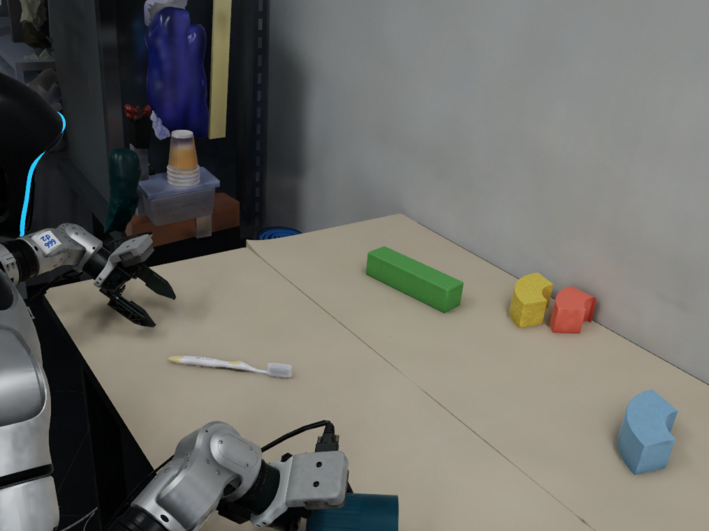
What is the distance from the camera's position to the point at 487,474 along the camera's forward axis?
89.8 cm

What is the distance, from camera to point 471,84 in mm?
1409

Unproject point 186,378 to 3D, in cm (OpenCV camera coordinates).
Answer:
(-24.4, 16.5, 102.9)

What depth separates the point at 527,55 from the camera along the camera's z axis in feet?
4.207

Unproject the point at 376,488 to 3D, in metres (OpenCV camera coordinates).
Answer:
(0.026, 0.272, 0.861)

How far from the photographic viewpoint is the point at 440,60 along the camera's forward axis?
1466 mm

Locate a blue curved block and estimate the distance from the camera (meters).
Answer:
(640,437), 0.907 meters

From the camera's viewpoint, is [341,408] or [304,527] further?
[341,408]

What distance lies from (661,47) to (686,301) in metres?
0.396

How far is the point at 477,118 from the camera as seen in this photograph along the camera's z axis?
4.639 feet

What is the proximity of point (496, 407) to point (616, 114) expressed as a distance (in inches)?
20.65

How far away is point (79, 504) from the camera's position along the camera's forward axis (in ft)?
5.945

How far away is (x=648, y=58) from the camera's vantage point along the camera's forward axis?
43.07 inches

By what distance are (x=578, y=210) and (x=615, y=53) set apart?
0.898 feet

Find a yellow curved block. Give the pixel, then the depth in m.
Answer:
(526,298), 1.227 m

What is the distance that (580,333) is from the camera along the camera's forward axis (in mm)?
1233

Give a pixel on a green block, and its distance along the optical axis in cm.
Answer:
(390, 266), 131.9 cm

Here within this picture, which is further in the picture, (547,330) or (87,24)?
(87,24)

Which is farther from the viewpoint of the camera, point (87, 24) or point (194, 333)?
point (87, 24)

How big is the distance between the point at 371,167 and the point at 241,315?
668 millimetres

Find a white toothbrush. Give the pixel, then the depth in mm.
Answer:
[198,361], 1053 mm

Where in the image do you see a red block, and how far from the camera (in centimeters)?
(572, 312), 121.2 centimeters
